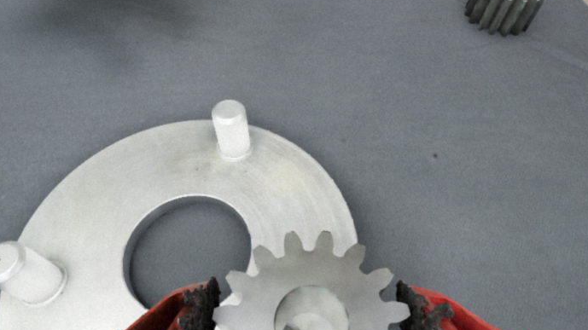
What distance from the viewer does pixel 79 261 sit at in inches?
5.71

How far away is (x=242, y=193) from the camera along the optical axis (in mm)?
163

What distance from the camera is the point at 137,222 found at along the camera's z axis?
6.10 inches

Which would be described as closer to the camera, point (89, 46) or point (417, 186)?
point (417, 186)

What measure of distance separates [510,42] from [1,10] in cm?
33.3

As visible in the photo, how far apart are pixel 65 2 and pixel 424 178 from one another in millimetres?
259

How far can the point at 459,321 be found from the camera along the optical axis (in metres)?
0.076

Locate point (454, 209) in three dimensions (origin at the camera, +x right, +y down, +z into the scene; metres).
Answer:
(0.074, 0.020, 0.170)

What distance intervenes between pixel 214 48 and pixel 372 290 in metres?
0.192

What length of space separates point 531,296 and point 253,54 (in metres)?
0.188

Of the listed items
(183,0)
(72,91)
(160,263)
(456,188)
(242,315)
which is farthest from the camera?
(183,0)

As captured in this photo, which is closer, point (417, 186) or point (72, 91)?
point (417, 186)

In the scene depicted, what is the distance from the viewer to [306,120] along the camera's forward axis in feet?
0.651

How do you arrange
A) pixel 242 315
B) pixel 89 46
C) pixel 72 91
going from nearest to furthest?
pixel 242 315
pixel 72 91
pixel 89 46

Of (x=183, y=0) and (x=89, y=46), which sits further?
(x=183, y=0)

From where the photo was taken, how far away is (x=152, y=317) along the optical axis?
0.069 metres

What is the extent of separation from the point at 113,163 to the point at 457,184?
0.161 meters

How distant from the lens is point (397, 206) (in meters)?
0.170

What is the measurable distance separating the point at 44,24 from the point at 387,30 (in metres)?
0.221

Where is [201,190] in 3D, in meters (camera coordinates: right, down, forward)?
(-0.040, 0.011, 0.164)

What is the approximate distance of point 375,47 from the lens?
23.3cm

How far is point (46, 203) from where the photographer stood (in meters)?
0.159

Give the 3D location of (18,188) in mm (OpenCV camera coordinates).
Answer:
(-127, 11, 173)
